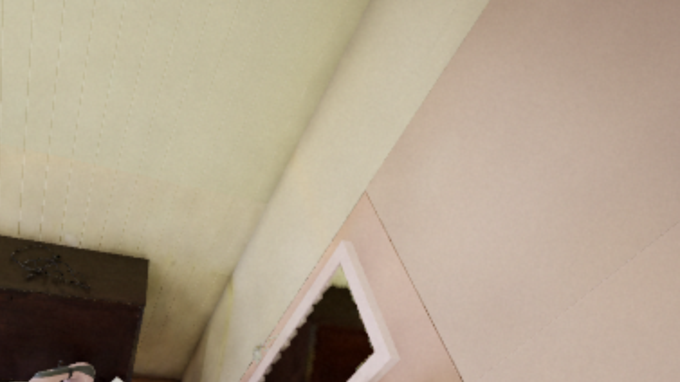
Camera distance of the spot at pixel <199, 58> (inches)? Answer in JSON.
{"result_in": 57.9}

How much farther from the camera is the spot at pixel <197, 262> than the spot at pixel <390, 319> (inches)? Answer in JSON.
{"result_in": 38.6}

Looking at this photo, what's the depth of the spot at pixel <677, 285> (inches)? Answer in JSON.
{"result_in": 24.6}

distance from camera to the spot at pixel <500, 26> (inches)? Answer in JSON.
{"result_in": 39.5}

